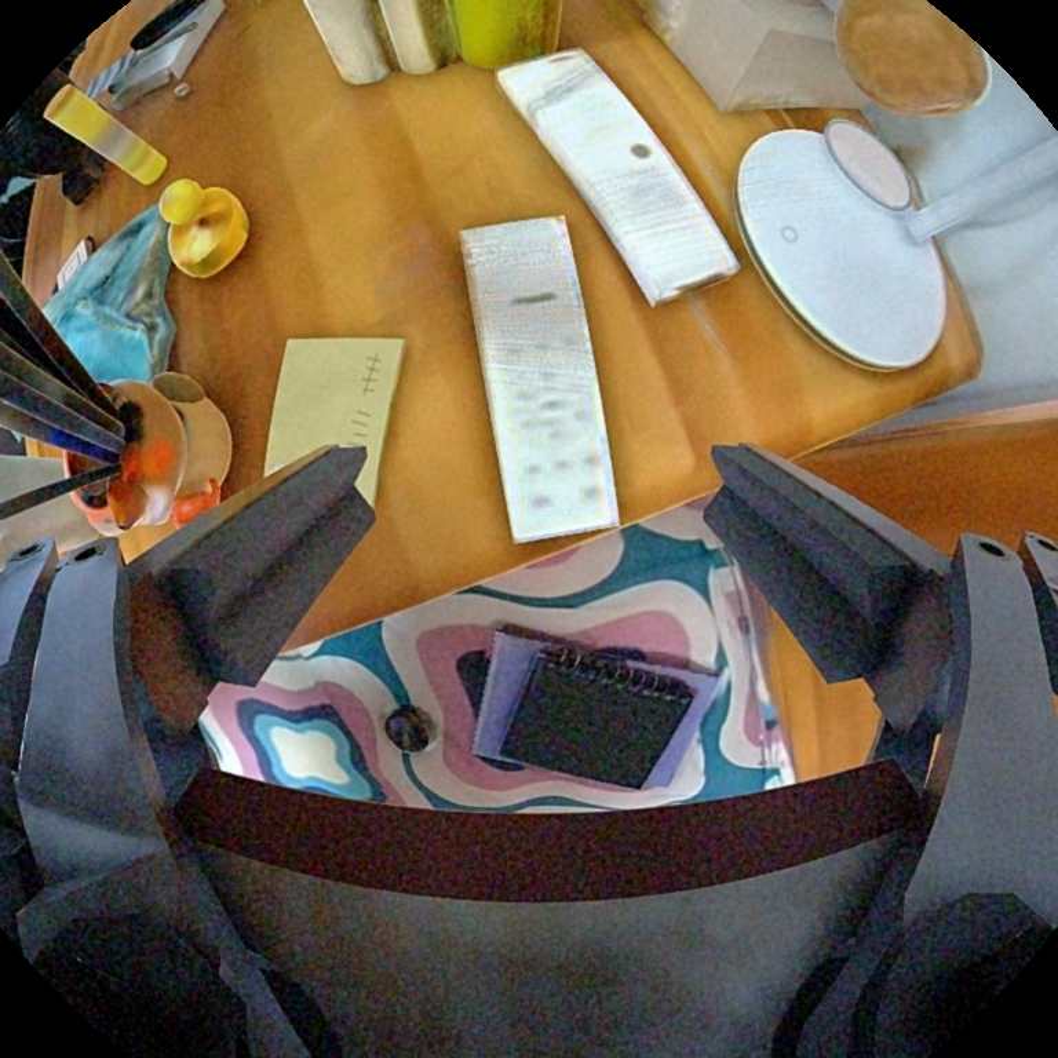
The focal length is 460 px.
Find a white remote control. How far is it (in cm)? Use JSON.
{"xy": [553, 378], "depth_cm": 17.0}
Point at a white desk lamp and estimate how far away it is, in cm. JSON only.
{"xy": [787, 182], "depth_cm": 15.5}
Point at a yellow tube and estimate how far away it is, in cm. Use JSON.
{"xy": [156, 174], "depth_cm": 15.7}
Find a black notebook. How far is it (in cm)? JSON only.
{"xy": [604, 721], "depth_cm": 39.4}
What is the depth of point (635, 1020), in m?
0.010
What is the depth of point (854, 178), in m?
0.150
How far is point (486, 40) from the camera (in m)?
0.136
